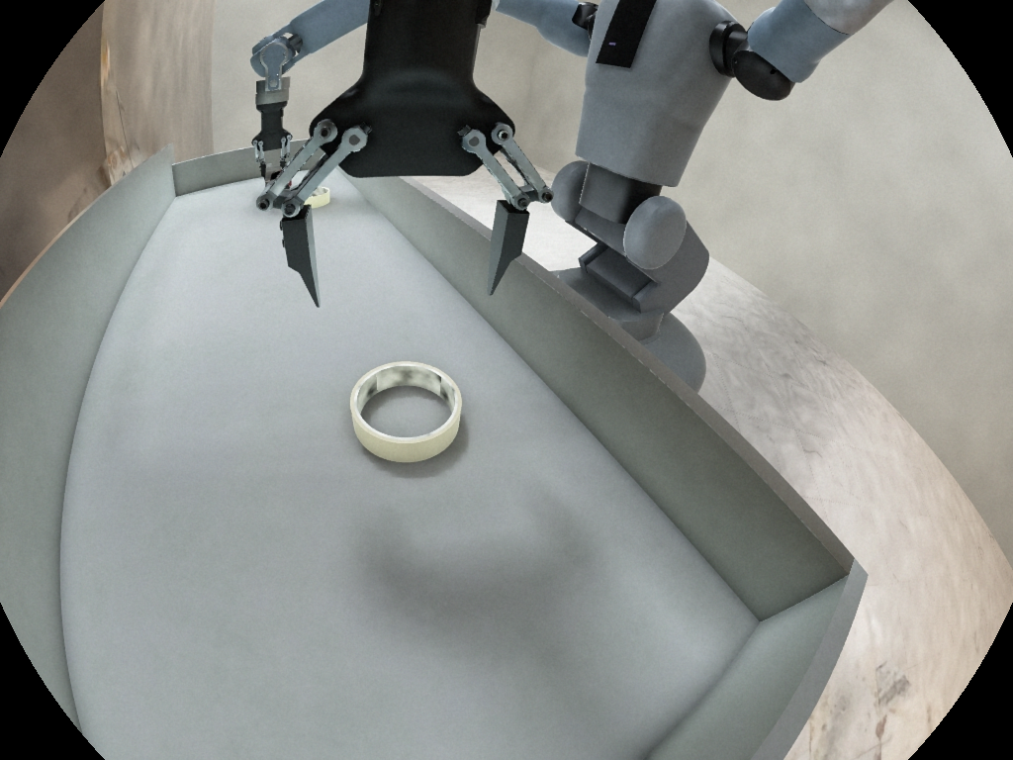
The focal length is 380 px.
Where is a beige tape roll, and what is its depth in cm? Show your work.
Location: (418, 449)
Endpoints: (351, 411), (460, 411)
Apparent size = 460 - 351 = 109 px
Actual size: about 8.1 cm
Depth = focal length * actual size / apparent size = 380 * 8.1 / 109 = 28.2 cm
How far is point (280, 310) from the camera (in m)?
0.367
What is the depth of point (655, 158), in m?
0.527
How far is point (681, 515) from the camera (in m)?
0.253
